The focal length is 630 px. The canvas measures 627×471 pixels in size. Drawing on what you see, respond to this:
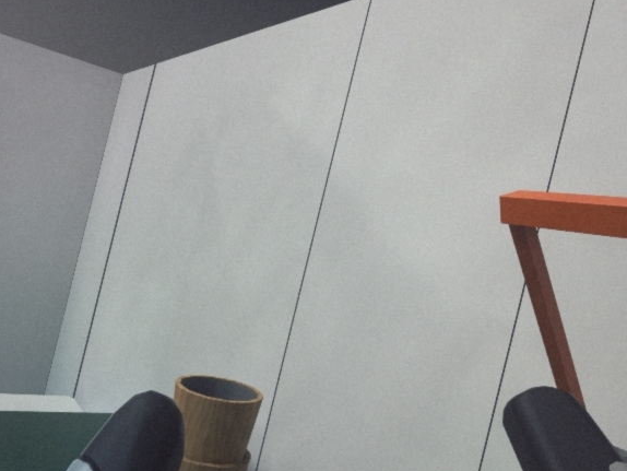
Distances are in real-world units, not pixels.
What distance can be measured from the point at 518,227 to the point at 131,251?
1413mm

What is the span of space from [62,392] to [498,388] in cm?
155.6

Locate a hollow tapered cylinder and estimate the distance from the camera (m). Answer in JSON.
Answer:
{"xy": [219, 440], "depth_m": 0.343}

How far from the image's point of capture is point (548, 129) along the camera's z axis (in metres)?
0.63

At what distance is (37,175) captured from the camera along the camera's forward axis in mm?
1901

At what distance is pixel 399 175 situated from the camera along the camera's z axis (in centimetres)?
81.9

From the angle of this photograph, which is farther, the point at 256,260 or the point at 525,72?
the point at 256,260

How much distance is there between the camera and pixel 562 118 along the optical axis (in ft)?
2.04

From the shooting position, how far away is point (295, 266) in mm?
989

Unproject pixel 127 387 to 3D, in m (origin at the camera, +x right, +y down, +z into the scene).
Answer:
(-0.429, 0.350, 1.445)

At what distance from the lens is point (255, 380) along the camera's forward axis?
1015mm

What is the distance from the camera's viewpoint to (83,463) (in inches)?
4.26

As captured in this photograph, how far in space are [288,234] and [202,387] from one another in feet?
2.12

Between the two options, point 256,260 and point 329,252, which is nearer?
point 329,252

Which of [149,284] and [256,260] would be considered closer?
[256,260]

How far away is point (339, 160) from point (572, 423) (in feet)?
2.79

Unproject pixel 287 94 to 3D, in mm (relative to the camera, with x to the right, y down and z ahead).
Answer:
(-46, -251, 1121)

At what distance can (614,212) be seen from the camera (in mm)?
263
